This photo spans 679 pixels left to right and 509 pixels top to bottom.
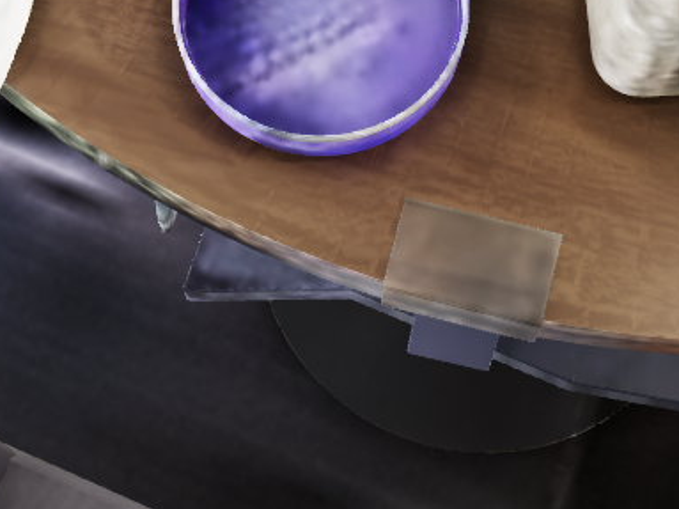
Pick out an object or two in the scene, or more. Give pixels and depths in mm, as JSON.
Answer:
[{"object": "purple jar lid", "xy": [268, 16], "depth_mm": 476}]

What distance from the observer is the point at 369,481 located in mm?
1511

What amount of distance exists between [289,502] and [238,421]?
10.1 centimetres

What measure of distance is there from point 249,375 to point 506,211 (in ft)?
3.623

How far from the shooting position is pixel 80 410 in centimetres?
153.4

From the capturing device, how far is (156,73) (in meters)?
0.473

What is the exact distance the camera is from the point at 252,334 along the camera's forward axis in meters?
1.557

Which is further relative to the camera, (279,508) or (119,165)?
(279,508)

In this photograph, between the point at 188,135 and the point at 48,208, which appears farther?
the point at 48,208

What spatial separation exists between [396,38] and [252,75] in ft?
0.155

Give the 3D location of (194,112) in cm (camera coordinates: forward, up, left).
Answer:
(46.9, 4.5, 4.6)

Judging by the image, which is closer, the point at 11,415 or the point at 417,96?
the point at 417,96

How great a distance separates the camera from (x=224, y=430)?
5.010 feet

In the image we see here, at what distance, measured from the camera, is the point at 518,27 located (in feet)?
1.564

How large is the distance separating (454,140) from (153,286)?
1.134 m

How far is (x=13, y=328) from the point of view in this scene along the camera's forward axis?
155.9cm

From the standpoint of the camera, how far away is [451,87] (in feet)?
1.544

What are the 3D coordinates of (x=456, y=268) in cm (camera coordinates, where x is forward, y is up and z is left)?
(45.1, -0.4, -3.6)
